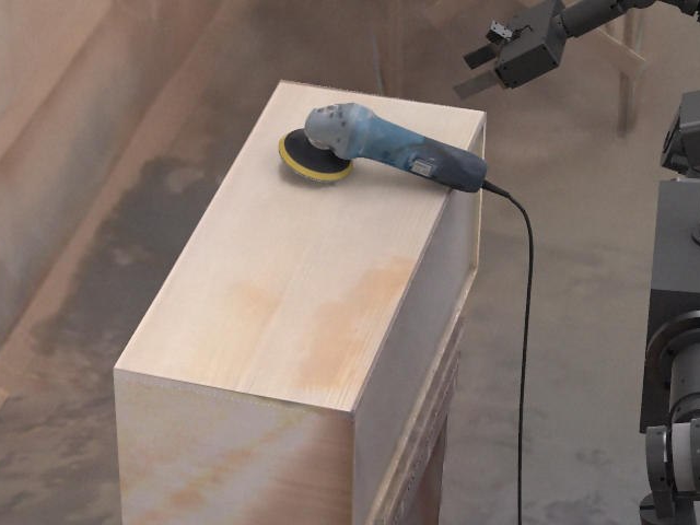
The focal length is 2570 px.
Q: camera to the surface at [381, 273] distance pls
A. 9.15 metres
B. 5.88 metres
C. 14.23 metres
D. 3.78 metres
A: D
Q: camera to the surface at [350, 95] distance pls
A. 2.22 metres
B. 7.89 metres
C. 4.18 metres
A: C
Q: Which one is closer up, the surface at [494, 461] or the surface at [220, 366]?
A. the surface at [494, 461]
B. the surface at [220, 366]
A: B
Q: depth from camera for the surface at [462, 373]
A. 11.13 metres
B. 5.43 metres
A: B
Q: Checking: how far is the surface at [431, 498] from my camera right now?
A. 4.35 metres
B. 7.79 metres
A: A
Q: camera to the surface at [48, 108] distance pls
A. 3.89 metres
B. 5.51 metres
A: B
